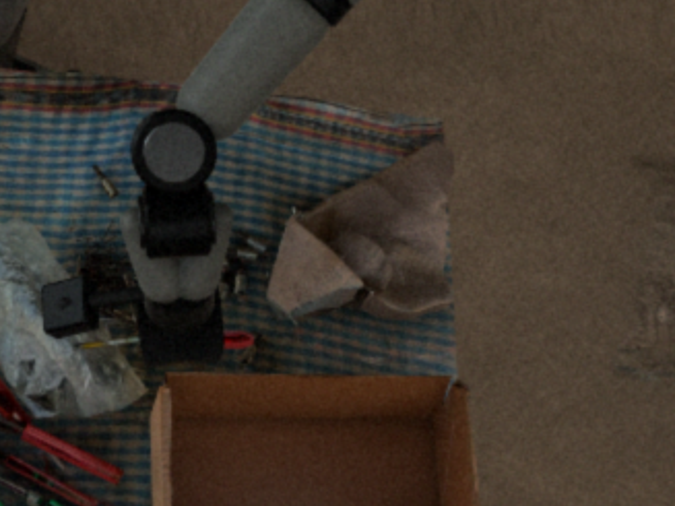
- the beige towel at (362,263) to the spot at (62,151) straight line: 1.0ft
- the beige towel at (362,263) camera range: 6.4ft
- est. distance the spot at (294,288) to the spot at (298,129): 0.6ft
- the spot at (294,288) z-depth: 6.4ft
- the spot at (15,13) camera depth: 6.6ft
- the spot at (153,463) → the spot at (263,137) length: 1.2ft
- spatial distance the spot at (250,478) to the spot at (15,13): 1.7ft
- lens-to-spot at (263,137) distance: 6.7ft
